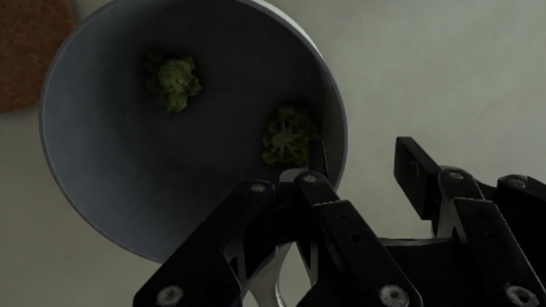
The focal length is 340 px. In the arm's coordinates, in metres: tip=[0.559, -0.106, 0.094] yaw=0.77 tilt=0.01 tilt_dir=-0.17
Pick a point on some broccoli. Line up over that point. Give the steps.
Broccoli: pixel (277, 126)
Going straight down, the gripper lands at: (340, 117)
Gap right in the picture: about -0.045 m
Gap up in the picture: about -0.040 m
Picture right, in the arm's axes = (cos(yaw), sin(yaw)) = (cos(0.77), sin(0.77)) = (0.718, 0.696)
Picture up, in the arm's axes = (-sin(yaw), cos(yaw)) = (-0.696, 0.718)
Move = gap right * picture right + gap up * picture up = -0.045 * (0.718, 0.696) + (-0.040) * (-0.696, 0.718) = (-0.004, -0.060) m
New position = tip + move = (0.559, -0.106) + (-0.004, -0.060) = (0.555, -0.166) m
Length of the move = sqrt((-0.004)^2 + (-0.060)^2) = 0.060 m
Lined up to begin with (within 0.02 m)? 0.060 >= 0.02, so no
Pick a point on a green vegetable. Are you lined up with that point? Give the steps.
Green vegetable: pixel (168, 89)
Going straight down, the gripper lands at: (340, 117)
Gap right in the picture: about -0.134 m
Gap up in the picture: about 0.002 m
Picture right, in the arm's axes = (cos(yaw), sin(yaw)) = (cos(0.77), sin(0.77)) = (0.718, 0.696)
Picture up, in the arm's axes = (-sin(yaw), cos(yaw)) = (-0.696, 0.718)
Move = gap right * picture right + gap up * picture up = -0.134 * (0.718, 0.696) + 0.002 * (-0.696, 0.718) = (-0.098, -0.092) m
New position = tip + move = (0.559, -0.106) + (-0.098, -0.092) = (0.461, -0.198) m
Length of the move = sqrt((-0.098)^2 + (-0.092)^2) = 0.134 m
Lined up (within 0.02 m)? 0.134 >= 0.02, so no
